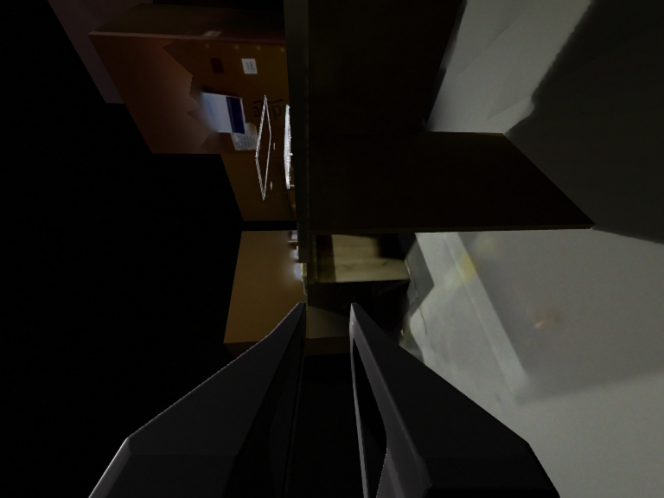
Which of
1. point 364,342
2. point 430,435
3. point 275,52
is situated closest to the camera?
point 430,435

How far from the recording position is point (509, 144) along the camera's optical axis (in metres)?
0.913

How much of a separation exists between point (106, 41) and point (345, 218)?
140.3cm

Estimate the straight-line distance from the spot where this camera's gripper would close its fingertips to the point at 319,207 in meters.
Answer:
0.543

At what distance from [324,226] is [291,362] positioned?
530mm

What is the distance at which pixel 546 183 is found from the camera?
77.1 cm

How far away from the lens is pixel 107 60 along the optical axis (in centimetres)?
118.1

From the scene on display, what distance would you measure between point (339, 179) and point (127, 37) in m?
1.227

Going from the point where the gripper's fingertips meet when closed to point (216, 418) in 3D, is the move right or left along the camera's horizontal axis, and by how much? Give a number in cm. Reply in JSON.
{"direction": "left", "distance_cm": 1.8}

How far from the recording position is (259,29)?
1286 millimetres

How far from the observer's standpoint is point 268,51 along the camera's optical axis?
1200 mm

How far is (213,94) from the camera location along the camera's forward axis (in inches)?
52.17

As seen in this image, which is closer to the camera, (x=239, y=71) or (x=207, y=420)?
(x=207, y=420)

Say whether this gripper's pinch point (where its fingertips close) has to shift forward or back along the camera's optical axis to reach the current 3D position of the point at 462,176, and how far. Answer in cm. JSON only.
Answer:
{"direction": "forward", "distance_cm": 65.1}

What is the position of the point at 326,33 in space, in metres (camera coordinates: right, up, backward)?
(-0.015, 0.561, -0.674)

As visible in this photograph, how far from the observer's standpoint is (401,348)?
2.78 inches

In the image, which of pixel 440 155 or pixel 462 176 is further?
pixel 440 155

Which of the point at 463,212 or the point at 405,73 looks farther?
the point at 405,73

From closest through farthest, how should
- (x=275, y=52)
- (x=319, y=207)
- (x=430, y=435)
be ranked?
1. (x=430, y=435)
2. (x=319, y=207)
3. (x=275, y=52)

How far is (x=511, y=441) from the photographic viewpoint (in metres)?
0.041

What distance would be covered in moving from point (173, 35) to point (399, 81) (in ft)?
3.578

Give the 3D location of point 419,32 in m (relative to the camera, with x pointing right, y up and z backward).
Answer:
(0.234, 0.577, -0.690)

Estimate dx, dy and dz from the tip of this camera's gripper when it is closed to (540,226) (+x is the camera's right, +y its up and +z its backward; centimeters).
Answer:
(52.8, 8.6, -53.8)

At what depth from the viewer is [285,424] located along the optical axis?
84 mm

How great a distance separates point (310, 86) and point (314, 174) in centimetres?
27.5

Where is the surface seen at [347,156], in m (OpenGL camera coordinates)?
(0.049, 0.283, -0.795)

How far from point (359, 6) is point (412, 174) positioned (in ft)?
1.419
